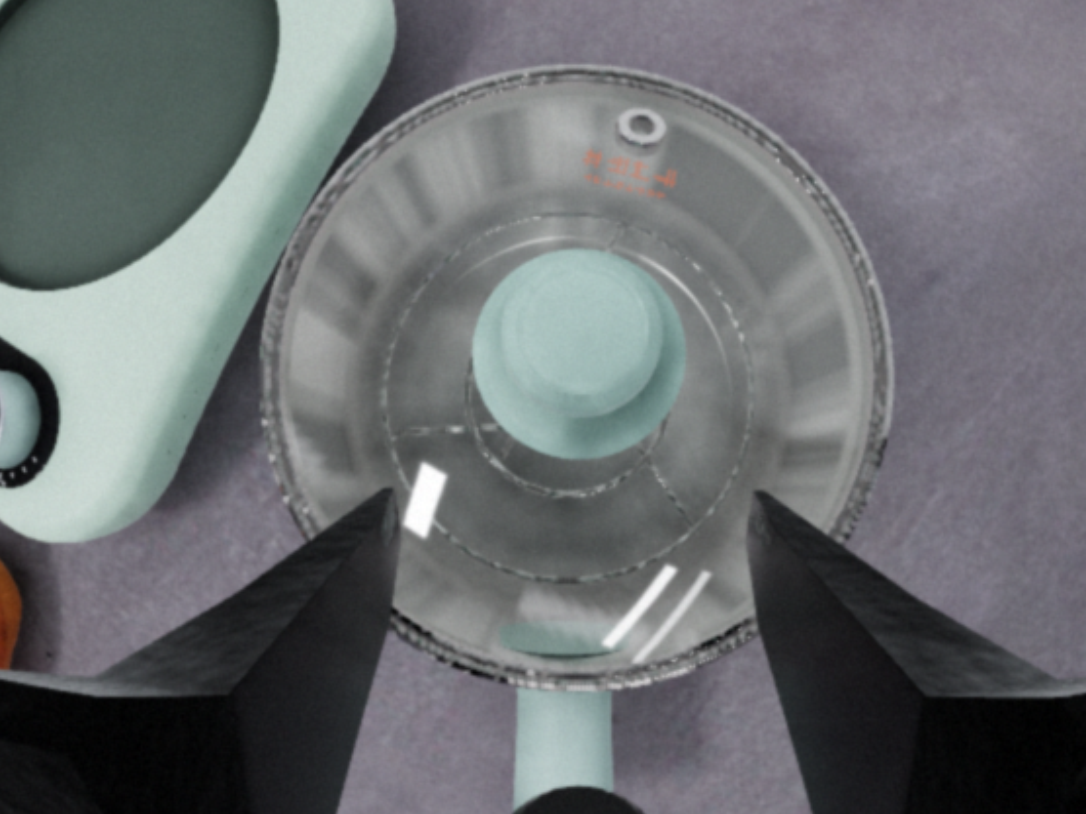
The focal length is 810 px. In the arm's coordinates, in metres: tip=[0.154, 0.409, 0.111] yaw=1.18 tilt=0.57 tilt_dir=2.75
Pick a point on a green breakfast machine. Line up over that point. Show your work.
Green breakfast machine: at (86, 229)
Where the gripper would land: (571, 513)
Offset right in the image ≈ -0.176 m
Offset up in the image ≈ 0.094 m
Image right, in the arm's axes = (cos(yaw), sin(yaw)) = (cos(1.18), sin(1.18)) = (0.381, 0.925)
Image up, in the arm's axes = (-sin(yaw), cos(yaw)) = (-0.925, 0.381)
Move = offset right × image right + offset up × image up = -0.176 × (0.381, 0.925) + 0.094 × (-0.925, 0.381) = (-0.154, -0.127) m
New position = tip + move = (0.154, 0.409) + (-0.154, -0.127) = (0.000, 0.282) m
Length of the move = √((-0.154)² + (-0.127)²) = 0.200 m
Lined up before moving (within 0.02 m)? 0.200 ≥ 0.02, so no
